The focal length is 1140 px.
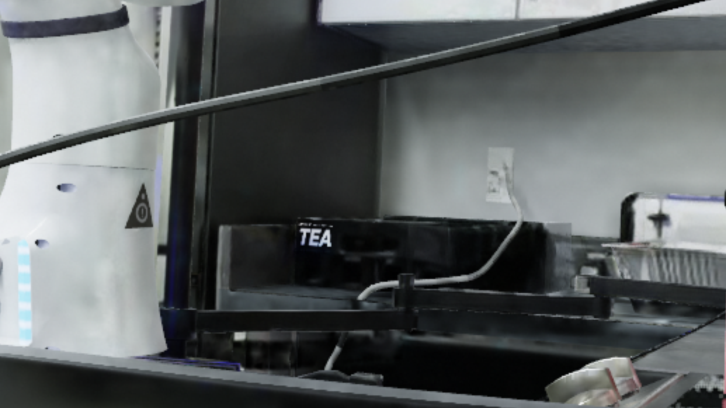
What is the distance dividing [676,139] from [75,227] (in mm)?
1522

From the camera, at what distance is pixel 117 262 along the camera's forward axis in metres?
0.857

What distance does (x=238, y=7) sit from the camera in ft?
6.102

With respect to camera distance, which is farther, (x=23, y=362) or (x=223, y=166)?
(x=223, y=166)

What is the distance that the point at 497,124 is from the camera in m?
2.279

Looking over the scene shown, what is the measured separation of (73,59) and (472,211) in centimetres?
152.6

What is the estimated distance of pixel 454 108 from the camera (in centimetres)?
231.9

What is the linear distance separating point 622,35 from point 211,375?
178.2 cm

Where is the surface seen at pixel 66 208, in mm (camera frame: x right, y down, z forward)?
(-217, 3, 844)

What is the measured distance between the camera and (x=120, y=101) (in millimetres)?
854

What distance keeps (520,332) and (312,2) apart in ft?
2.574

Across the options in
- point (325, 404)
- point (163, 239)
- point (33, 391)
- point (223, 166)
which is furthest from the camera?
point (223, 166)

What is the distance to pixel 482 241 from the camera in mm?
2046

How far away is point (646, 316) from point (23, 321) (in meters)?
1.059

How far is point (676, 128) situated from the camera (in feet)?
6.992

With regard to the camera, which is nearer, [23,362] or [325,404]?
[325,404]

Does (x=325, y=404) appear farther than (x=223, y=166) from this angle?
No

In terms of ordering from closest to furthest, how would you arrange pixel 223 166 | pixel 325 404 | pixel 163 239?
pixel 325 404, pixel 163 239, pixel 223 166

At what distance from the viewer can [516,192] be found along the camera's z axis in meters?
2.261

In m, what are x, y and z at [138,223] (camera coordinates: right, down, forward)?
(-0.171, 0.015, 0.872)

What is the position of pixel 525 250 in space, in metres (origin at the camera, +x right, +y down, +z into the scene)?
(0.288, 0.082, 2.012)

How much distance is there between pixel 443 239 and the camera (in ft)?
6.733

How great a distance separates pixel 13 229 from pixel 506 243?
3.753ft
